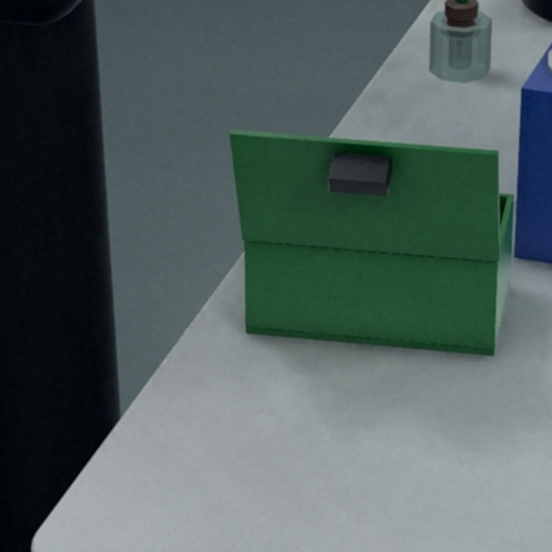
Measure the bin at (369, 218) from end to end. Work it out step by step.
Real size ≈ 17.7 cm
Opposite edges: (241, 233), (511, 254)
Size in the image = √((511 − 241)² + (254 − 233)²) = 271 px
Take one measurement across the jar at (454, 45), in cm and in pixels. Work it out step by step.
Real size ≈ 4.8 cm
Opposite edges: (430, 45), (490, 47)
Size in the image = √((490 − 430)² + (47 − 45)²) = 60 px
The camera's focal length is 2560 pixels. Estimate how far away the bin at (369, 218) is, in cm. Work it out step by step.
Depth = focal length × real size ÷ size in the image = 2560 × 17.7 ÷ 271 = 167.2 cm
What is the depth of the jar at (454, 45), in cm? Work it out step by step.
Depth = focal length × real size ÷ size in the image = 2560 × 4.8 ÷ 60 = 204.8 cm
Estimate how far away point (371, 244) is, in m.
1.625
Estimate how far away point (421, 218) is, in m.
1.598
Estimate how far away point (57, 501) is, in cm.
214.5
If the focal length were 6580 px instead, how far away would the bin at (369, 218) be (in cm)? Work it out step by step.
Depth = focal length × real size ÷ size in the image = 6580 × 17.7 ÷ 271 = 429.8 cm
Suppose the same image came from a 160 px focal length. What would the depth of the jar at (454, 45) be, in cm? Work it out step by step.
Depth = focal length × real size ÷ size in the image = 160 × 4.8 ÷ 60 = 12.8 cm
